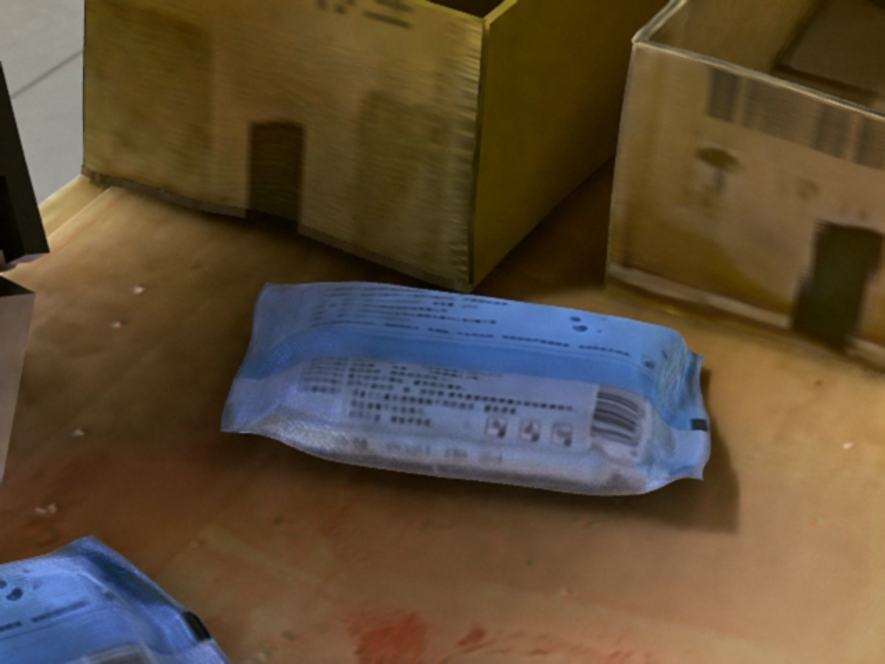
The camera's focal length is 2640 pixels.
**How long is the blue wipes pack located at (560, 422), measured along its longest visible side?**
4.9 in.

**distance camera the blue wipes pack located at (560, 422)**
26.2 in.

